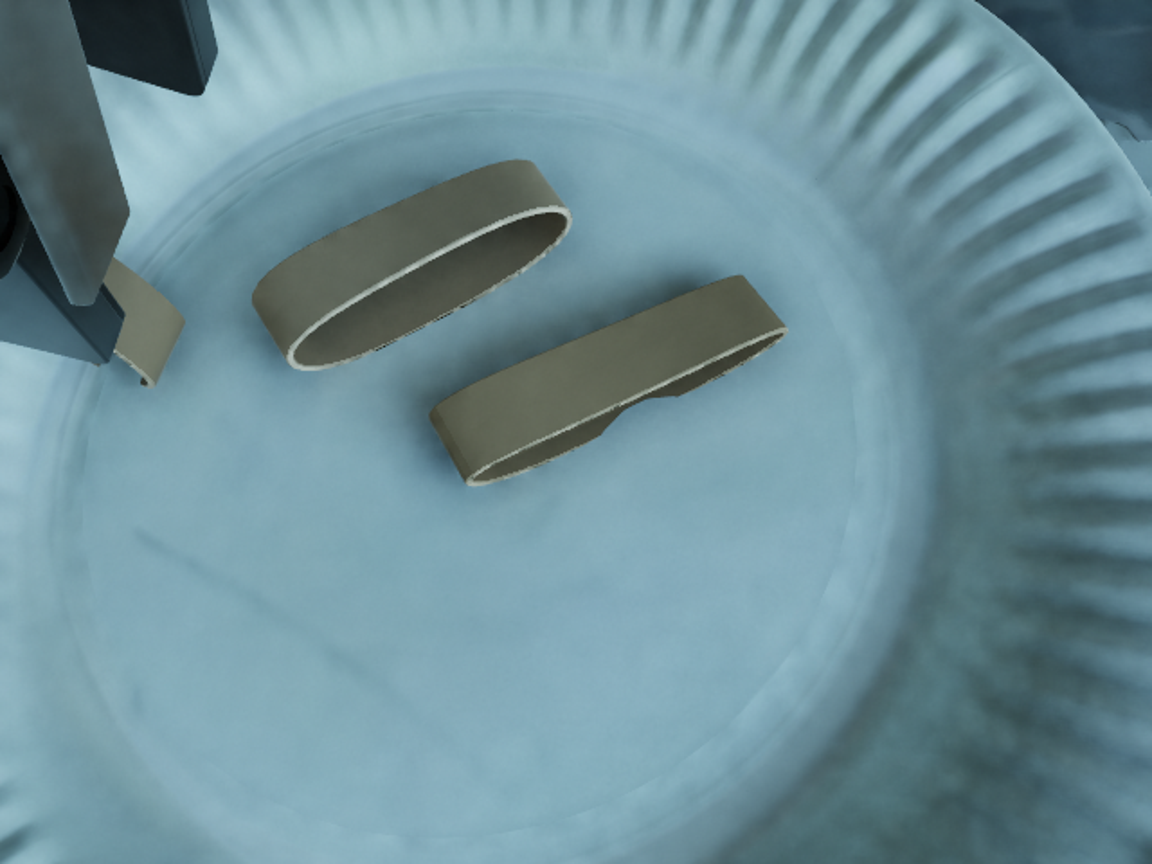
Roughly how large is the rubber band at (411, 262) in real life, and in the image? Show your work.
Physical span ≈ 5.2 cm
Opposite edges: (270, 333), (556, 190)
Span in the image = √((556 - 270)² + (333 - 190)²) = 320 px
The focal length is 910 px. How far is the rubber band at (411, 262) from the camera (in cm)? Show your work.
Distance from the camera = focal length × physical span / span in the image = 910 × 5.2 / 320 = 14.8 cm
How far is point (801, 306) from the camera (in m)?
0.153
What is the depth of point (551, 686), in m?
0.133
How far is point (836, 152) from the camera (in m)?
0.162
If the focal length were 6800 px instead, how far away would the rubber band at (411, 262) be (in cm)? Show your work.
Distance from the camera = focal length × physical span / span in the image = 6800 × 5.2 / 320 = 110.5 cm
